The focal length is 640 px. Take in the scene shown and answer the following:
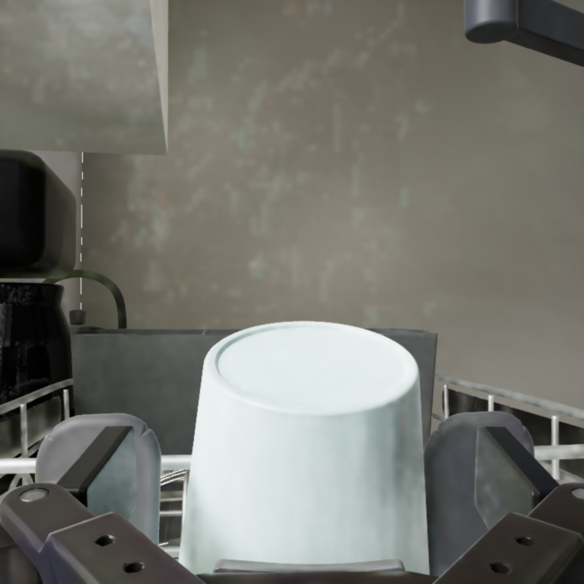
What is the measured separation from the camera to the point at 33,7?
0.620 metres

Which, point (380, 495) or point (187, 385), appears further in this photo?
point (187, 385)

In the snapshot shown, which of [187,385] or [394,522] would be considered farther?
[187,385]

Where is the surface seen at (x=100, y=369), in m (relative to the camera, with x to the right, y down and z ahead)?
(-0.156, 0.064, 0.522)

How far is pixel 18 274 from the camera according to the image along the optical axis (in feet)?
2.094

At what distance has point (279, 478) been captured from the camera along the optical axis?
14.4cm

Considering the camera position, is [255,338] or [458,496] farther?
[458,496]

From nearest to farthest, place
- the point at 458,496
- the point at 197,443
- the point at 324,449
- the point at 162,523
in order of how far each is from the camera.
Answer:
the point at 324,449, the point at 197,443, the point at 458,496, the point at 162,523

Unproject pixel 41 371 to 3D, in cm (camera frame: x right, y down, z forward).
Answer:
(-23.0, 7.3, 58.7)

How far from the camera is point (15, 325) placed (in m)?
0.583

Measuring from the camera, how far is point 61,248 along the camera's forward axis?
2.094 feet

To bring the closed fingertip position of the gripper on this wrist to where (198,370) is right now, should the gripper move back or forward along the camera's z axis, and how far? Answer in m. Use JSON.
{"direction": "forward", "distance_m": 0.353}

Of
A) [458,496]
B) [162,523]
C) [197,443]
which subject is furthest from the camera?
[162,523]

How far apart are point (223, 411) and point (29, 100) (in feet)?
2.847

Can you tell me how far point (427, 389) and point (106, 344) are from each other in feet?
0.890

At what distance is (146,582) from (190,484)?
86 millimetres

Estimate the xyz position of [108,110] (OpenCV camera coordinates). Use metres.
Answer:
(-0.267, -0.264, 0.930)

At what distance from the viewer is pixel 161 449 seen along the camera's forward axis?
531 millimetres

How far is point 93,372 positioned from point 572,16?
464 mm

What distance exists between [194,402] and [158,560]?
45.0 centimetres

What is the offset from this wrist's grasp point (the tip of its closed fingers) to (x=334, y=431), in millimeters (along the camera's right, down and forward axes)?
(6, -11, -35)

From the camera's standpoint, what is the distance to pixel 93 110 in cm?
93.0

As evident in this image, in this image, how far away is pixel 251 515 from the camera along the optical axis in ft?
0.485

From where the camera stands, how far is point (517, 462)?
0.137m

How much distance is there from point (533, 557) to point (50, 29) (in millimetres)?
715

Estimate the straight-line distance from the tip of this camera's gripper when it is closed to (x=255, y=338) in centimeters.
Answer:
3.2

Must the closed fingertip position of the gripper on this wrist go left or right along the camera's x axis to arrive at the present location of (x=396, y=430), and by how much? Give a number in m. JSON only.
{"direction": "right", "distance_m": 0.021}
